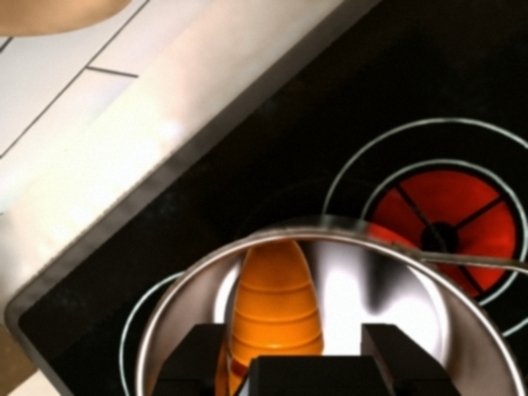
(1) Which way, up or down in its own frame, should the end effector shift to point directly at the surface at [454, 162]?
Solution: up
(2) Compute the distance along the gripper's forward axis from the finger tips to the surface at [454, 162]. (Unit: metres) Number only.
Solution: 0.010
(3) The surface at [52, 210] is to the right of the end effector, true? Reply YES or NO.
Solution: NO
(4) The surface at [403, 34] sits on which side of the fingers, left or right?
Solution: right
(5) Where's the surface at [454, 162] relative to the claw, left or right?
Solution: right
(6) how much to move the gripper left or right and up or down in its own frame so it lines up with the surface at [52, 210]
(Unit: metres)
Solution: left 0.112 and up 0.041
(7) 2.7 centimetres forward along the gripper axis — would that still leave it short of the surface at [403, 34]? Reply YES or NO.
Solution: NO
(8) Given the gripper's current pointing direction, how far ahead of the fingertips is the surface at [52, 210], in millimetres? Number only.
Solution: 51
